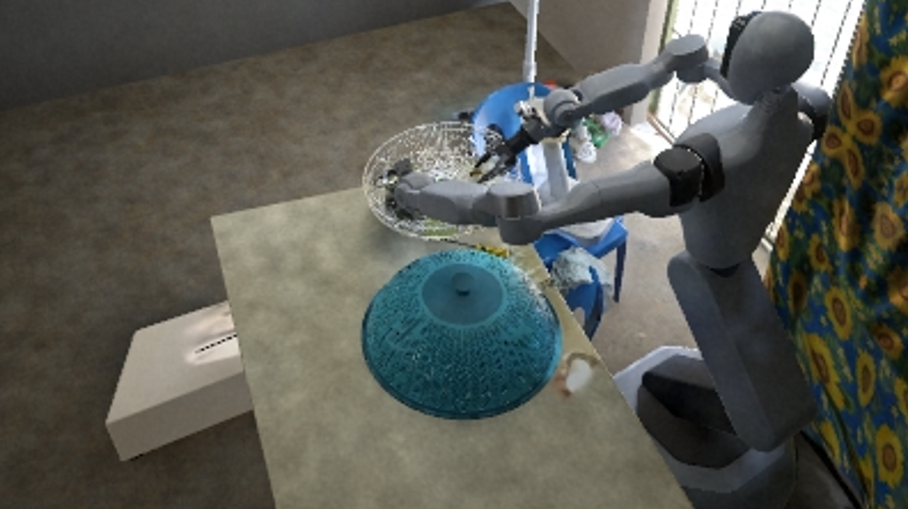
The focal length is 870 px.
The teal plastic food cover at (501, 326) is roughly 41 cm across.
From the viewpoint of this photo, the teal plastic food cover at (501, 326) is 193 cm away.
